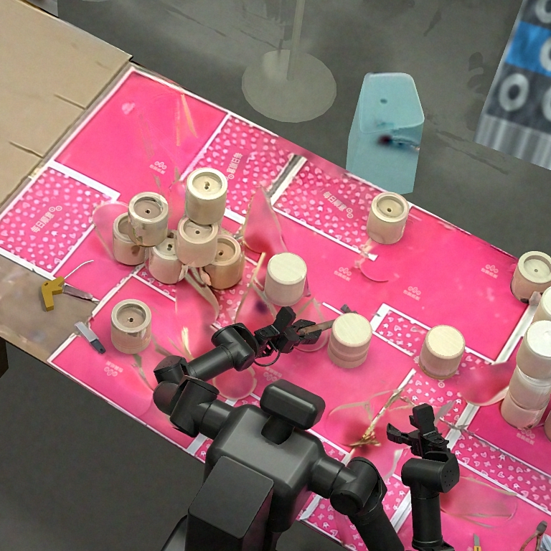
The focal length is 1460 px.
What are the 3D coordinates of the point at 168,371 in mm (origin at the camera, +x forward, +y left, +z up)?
(4035, 294, -265)

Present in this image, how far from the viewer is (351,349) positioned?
445.3cm

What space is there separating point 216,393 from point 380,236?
48.08 inches

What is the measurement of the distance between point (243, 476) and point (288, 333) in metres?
0.90

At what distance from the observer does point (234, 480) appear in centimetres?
350.7

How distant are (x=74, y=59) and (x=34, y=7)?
0.30m

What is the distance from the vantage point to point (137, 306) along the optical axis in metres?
4.47

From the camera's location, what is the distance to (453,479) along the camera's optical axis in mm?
3731

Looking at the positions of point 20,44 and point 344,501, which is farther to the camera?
point 20,44

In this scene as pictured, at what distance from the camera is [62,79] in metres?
5.13

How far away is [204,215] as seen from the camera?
445.0 centimetres

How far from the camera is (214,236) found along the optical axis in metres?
4.47

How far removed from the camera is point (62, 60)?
518.0 cm

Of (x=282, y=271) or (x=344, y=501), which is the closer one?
(x=344, y=501)

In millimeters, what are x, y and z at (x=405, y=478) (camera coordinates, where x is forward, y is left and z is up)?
(3748, -334, -520)

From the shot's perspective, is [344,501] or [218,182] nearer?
[344,501]

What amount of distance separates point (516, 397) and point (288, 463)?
3.326 ft

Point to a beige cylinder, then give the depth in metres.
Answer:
(123,336), 4.430 metres
